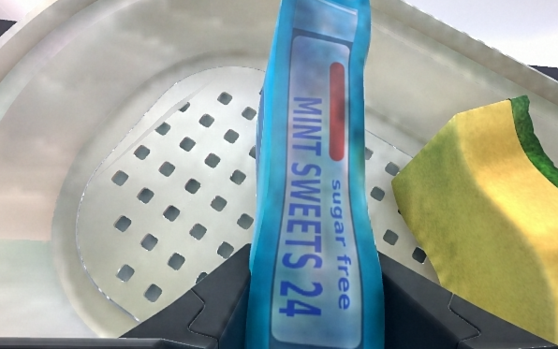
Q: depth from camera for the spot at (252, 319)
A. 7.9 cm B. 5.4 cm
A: A
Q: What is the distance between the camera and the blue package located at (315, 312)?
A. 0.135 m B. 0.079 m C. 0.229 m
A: B
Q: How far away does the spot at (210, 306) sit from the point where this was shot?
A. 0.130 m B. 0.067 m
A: B
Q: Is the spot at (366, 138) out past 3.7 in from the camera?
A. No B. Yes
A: B
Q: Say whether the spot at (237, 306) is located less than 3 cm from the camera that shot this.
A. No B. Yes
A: A
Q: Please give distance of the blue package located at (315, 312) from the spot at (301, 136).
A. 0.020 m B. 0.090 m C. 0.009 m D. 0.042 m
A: D
